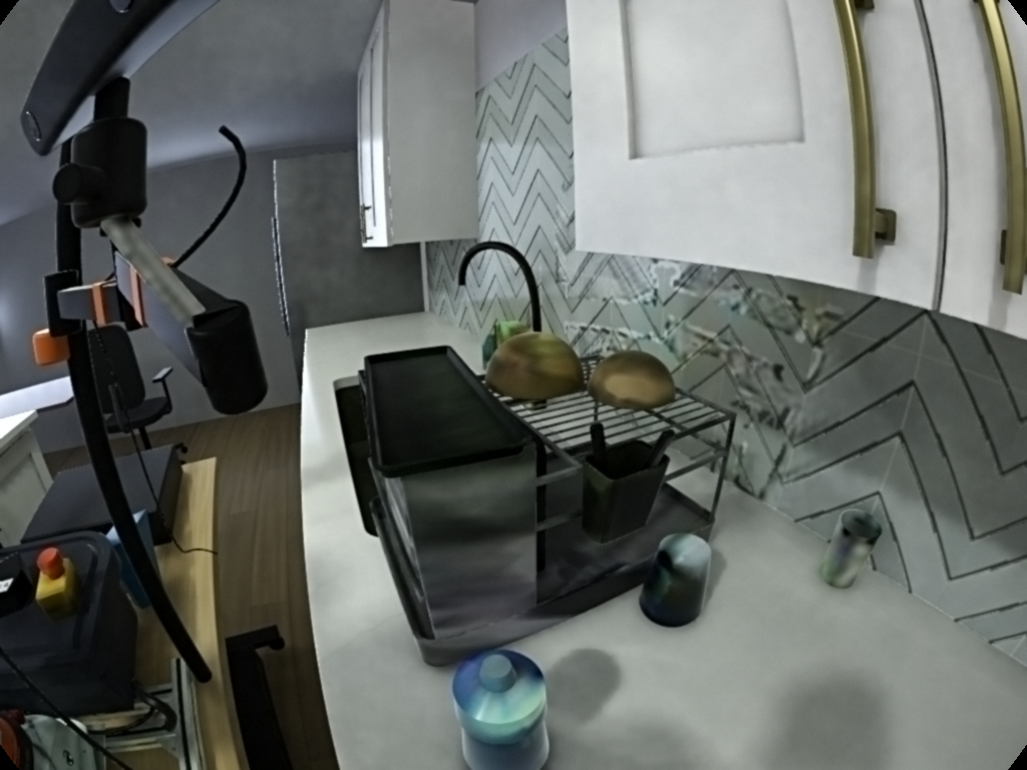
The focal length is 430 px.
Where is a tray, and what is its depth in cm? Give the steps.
Position in the image: (404, 412)
Edges: (367, 418), (498, 401)
Span in the image = √((498 - 367)² + (418 - 401)²) = 132 px
True span ≈ 11.3 cm
Depth = focal length × true span / span in the image = 430 × 11.3 / 132 = 36.8 cm
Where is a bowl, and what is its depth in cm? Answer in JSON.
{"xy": [640, 386], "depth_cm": 45.6}
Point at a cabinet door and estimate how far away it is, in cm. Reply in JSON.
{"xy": [376, 156], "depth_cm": 135.9}
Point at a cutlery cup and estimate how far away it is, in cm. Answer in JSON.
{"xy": [631, 497], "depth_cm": 32.9}
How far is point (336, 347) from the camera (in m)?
1.571
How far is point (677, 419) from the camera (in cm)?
74.3
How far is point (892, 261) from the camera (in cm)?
14.4
